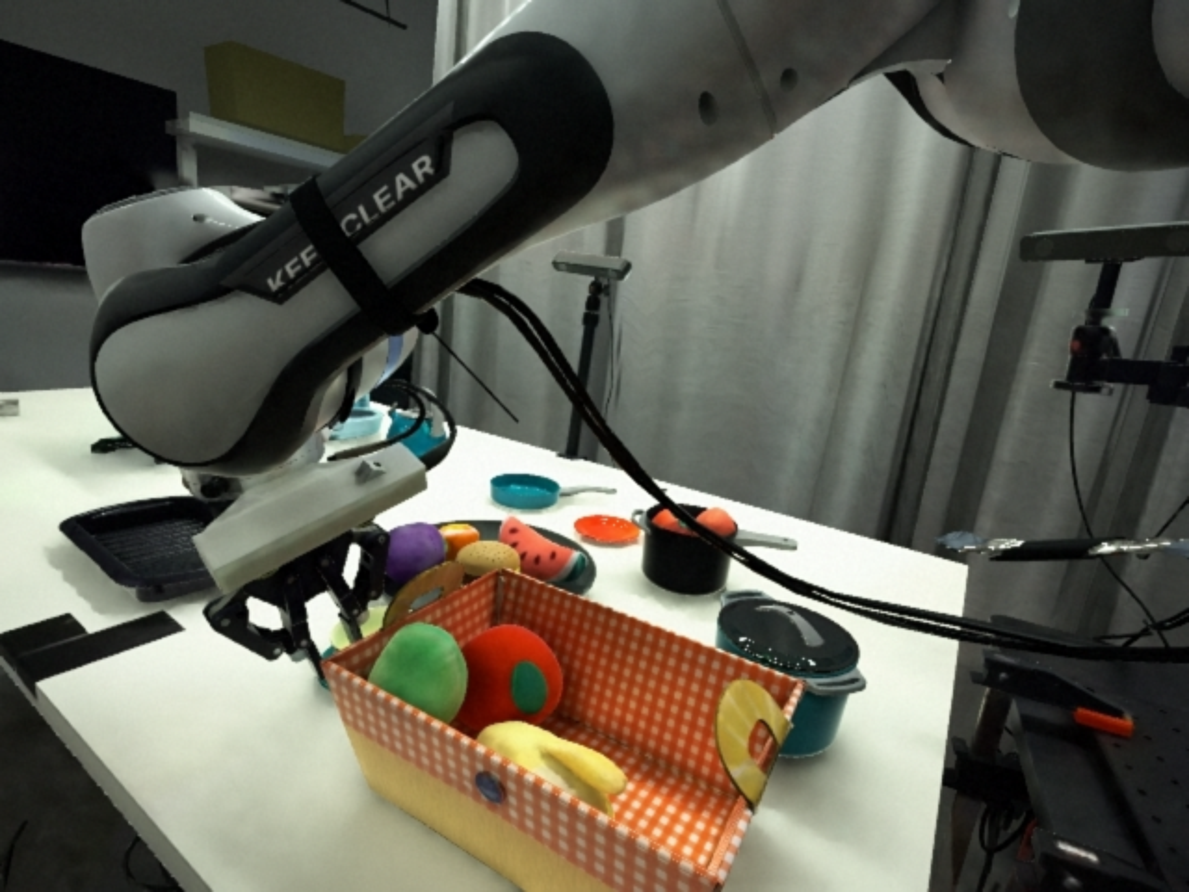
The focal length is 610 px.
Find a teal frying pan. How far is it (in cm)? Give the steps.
Location: (522, 489)
Opposite edges: (490, 491), (616, 491)
Size in the image = 616 - 490 = 126 px
True size: about 21.0 cm
Depth = focal length * true size / size in the image = 610 * 21.0 / 126 = 101.7 cm
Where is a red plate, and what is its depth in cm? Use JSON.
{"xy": [606, 524], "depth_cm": 91.4}
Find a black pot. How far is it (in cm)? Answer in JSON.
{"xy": [679, 562], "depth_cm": 70.6}
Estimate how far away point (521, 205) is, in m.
0.223
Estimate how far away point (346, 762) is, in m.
0.428
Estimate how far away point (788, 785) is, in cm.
44.9
